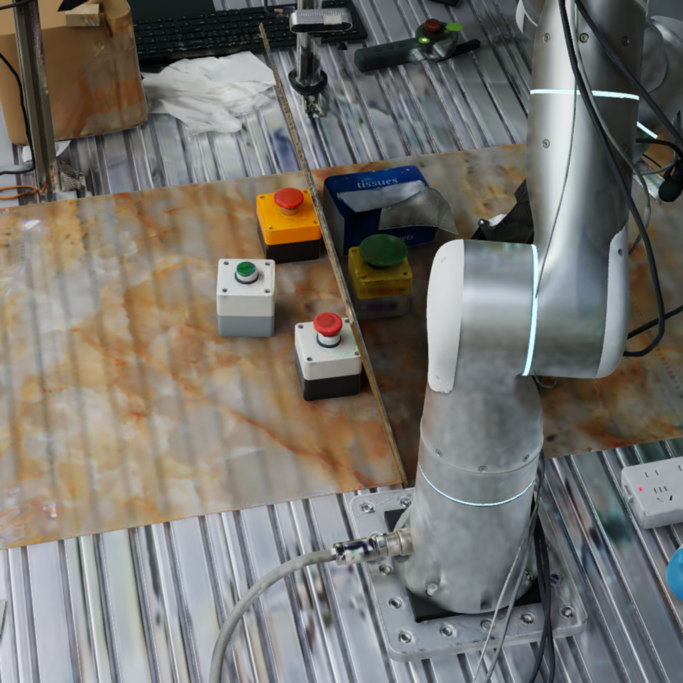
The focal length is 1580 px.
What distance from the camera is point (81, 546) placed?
5.788ft

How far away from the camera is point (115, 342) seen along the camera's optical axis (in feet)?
6.565

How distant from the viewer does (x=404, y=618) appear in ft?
5.532

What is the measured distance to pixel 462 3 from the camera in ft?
8.566

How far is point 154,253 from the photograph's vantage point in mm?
2129

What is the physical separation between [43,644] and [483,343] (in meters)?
0.590

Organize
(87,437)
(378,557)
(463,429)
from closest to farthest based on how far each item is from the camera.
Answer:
(463,429) < (378,557) < (87,437)

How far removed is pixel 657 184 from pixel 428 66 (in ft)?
2.005

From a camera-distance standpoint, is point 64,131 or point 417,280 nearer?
point 417,280

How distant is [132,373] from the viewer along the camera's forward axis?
1.961 m

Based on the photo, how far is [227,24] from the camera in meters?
2.511

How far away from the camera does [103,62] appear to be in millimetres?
2234

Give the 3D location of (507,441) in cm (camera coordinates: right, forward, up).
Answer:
(16.1, 153.7, -9.7)

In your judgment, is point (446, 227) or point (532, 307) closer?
point (532, 307)

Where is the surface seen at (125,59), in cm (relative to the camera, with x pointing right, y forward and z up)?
(-30.6, 224.4, 39.9)

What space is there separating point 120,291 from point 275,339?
22.3cm

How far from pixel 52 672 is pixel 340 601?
315 mm
